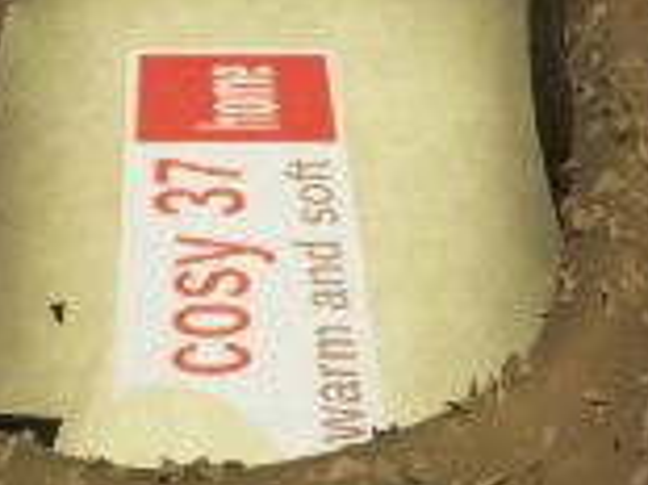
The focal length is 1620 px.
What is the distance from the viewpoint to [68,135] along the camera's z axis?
0.610ft

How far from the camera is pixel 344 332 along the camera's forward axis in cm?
16.1

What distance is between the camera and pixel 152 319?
6.35 inches

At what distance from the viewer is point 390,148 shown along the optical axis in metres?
0.184

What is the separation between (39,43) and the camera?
196mm

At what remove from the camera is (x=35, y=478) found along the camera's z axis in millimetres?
78

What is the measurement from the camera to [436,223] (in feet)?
0.580

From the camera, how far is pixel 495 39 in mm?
195

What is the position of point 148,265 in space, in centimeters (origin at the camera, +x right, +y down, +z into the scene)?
(-1.8, 0.2, 16.6)

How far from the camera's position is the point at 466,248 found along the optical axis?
0.175m
